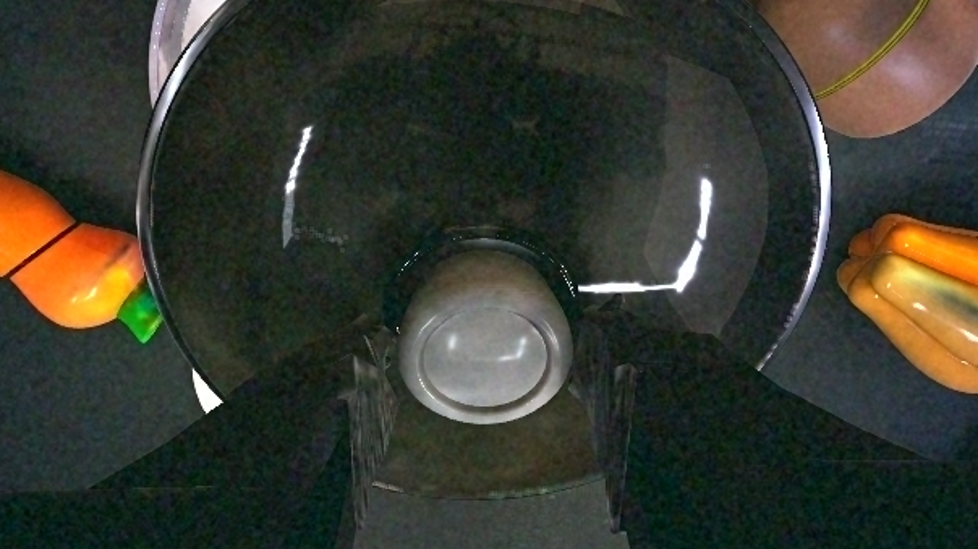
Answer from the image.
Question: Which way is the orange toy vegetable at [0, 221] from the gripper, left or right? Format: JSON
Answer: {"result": "left"}

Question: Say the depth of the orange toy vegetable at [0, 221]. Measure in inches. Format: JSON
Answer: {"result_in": 8.4}

